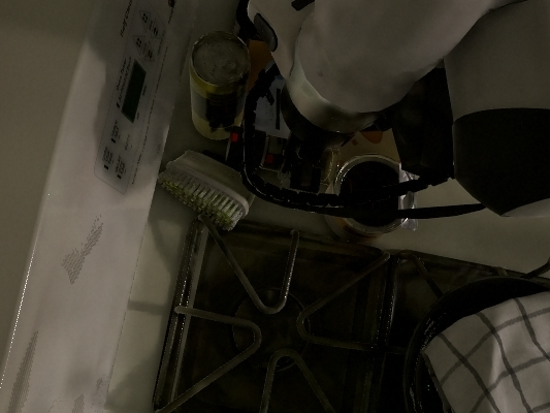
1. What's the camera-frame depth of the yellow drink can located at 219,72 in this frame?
0.509 m
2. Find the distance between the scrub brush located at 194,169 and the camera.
0.608 m
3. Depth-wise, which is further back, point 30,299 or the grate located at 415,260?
the grate located at 415,260
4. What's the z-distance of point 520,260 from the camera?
0.652 m
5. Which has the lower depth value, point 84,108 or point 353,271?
point 84,108
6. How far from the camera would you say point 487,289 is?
0.570 m
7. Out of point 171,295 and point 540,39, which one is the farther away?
point 171,295
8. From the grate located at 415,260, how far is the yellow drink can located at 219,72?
0.280 m
